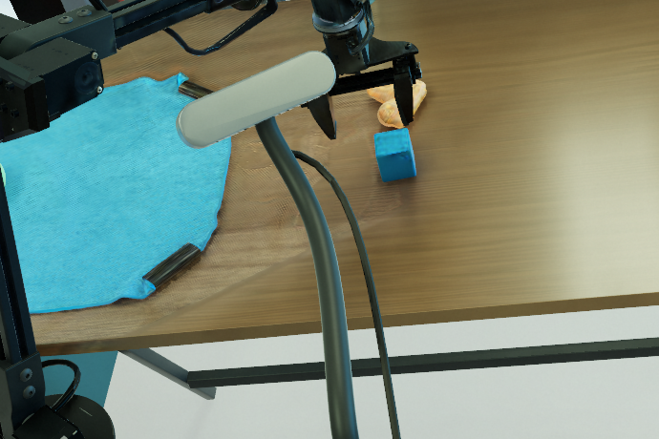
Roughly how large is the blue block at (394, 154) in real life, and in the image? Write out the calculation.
Real size ≈ 4.0 cm
Edges: (390, 130), (399, 179)
Size in pixels = sqrt((399 - 390)^2 + (179 - 130)^2) = 50 px
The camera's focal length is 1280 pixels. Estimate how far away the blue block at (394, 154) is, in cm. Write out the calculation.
Depth = focal length * real size / size in pixels = 1280 * 4.0 / 50 = 102.4 cm
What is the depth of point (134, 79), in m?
1.239
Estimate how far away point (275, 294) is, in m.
0.981
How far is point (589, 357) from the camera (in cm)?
162.4
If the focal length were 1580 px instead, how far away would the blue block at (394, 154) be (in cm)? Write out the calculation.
Depth = focal length * real size / size in pixels = 1580 * 4.0 / 50 = 126.4 cm
